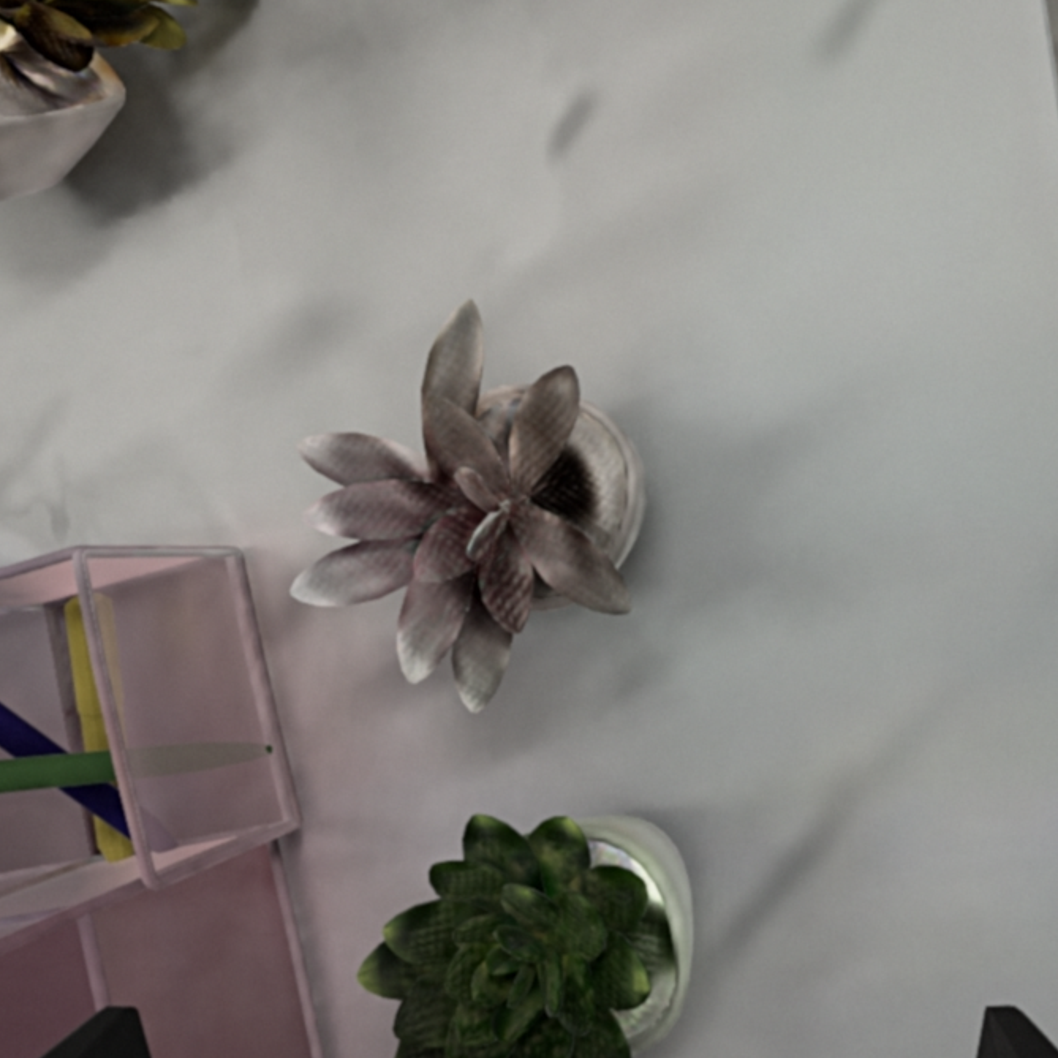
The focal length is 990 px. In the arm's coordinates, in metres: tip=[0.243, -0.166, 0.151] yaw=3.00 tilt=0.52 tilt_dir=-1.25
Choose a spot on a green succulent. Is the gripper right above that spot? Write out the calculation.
Green succulent: at (481, 970)
Spot straight below the gripper: (789, 713)
Error right in the picture: about -0.065 m
Error up in the picture: about -0.051 m
Picture right, in the arm's axes = (cos(yaw), sin(yaw)) = (cos(3.00), sin(3.00)) = (-0.990, 0.141)
Picture up, in the arm's axes = (-sin(yaw), cos(yaw)) = (-0.141, -0.990)
Move = error right * picture right + error up * picture up = -0.065 * (-0.990, 0.141) + (-0.051) * (-0.141, -0.990) = (0.072, 0.041) m
Goal = tip + move = (0.243, -0.166) + (0.072, 0.041) = (0.315, -0.125) m
Distance to move = sqrt(0.072^2 + 0.041^2) = 0.083 m
Lined up (within 0.02 m)? 0.083 >= 0.02, so no
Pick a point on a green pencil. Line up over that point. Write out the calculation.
Green pencil: at (16, 777)
Spot straight below the gripper: (789, 713)
Error right in the picture: about -0.205 m
Error up in the picture: about -0.014 m
Picture right, in the arm's axes = (cos(yaw), sin(yaw)) = (cos(3.00), sin(3.00)) = (-0.990, 0.141)
Picture up, in the arm's axes = (-sin(yaw), cos(yaw)) = (-0.141, -0.990)
Move = error right * picture right + error up * picture up = -0.205 * (-0.990, 0.141) + (-0.014) * (-0.141, -0.990) = (0.205, -0.015) m
Goal = tip + move = (0.243, -0.166) + (0.205, -0.015) = (0.448, -0.181) m
Distance to move = sqrt(0.205^2 + (-0.015)^2) = 0.206 m
Lined up before the move (within 0.02 m)? 0.206 >= 0.02, so no
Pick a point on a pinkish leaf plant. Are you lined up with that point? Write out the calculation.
Pinkish leaf plant: at (557, 536)
Spot straight below the gripper: (789, 713)
Error right in the picture: about -0.047 m
Error up in the picture: about 0.052 m
Picture right, in the arm's axes = (cos(yaw), sin(yaw)) = (cos(3.00), sin(3.00)) = (-0.990, 0.141)
Picture up, in the arm's axes = (-sin(yaw), cos(yaw)) = (-0.141, -0.990)
Move = error right * picture right + error up * picture up = -0.047 * (-0.990, 0.141) + 0.052 * (-0.141, -0.990) = (0.039, -0.058) m
Goal = tip + move = (0.243, -0.166) + (0.039, -0.058) = (0.282, -0.224) m
Distance to move = sqrt(0.039^2 + (-0.058)^2) = 0.070 m
Lined up (within 0.02 m)? 0.070 >= 0.02, so no
